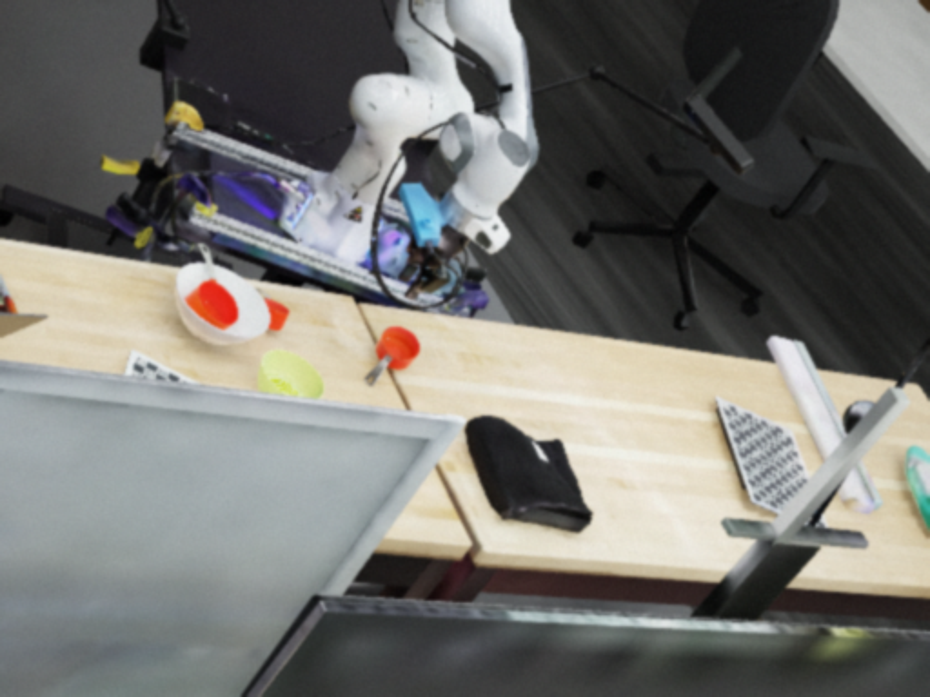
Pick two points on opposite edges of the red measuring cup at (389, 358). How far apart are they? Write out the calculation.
Real span ≈ 6.2 cm
Endpoints: (376, 345), (401, 370)
Span in the image = √((401 - 376)² + (370 - 345)²) = 35 px
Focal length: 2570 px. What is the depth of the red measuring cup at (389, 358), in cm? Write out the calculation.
Depth = focal length · real span / span in the image = 2570 · 6.2 / 35 = 455.3 cm
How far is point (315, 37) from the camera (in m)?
5.405
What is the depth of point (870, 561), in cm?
493.2
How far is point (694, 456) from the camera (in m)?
4.876
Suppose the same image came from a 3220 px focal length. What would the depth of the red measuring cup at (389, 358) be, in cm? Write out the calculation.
Depth = focal length · real span / span in the image = 3220 · 6.2 / 35 = 570.4 cm
